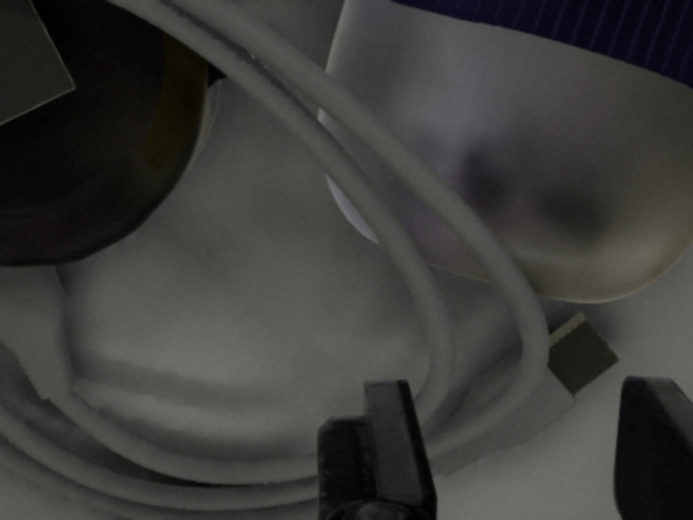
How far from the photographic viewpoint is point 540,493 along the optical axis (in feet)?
0.797

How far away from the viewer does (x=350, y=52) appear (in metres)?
0.179

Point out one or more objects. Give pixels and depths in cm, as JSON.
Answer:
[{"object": "coiled white cable", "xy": [536, 397], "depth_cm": 22.7}]

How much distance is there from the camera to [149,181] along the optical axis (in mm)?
187

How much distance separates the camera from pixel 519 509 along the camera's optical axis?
244 millimetres

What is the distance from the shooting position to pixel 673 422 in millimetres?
146

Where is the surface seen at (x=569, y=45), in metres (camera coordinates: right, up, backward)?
(0.034, 0.033, -0.170)

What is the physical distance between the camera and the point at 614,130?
0.570ft

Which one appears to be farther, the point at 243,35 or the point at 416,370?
the point at 416,370

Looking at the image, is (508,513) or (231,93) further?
(508,513)

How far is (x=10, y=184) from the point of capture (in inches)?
7.26

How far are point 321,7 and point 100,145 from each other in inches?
2.11

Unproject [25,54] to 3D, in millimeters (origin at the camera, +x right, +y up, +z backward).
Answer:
(-51, 33, -174)

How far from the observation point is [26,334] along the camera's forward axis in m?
0.219

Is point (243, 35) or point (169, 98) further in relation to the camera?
point (169, 98)

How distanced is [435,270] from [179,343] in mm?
55

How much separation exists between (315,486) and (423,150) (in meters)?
0.086

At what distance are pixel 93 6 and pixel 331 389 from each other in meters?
0.096
